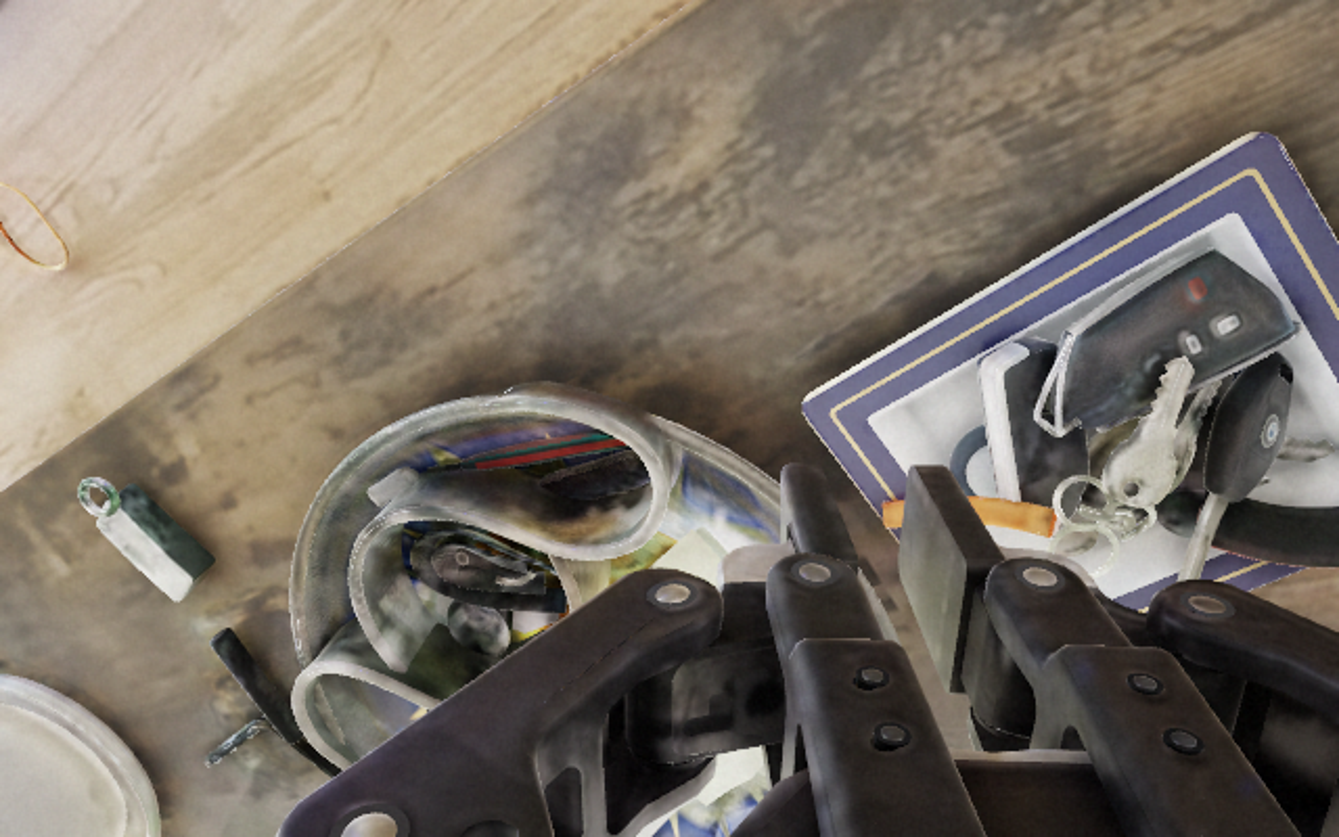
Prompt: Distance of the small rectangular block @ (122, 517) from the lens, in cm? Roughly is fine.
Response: 46

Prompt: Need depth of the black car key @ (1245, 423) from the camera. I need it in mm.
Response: 303

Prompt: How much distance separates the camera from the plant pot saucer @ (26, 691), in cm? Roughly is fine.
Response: 55

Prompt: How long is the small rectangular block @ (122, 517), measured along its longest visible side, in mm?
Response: 70

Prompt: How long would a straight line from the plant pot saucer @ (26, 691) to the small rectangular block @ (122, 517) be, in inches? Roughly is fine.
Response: 7

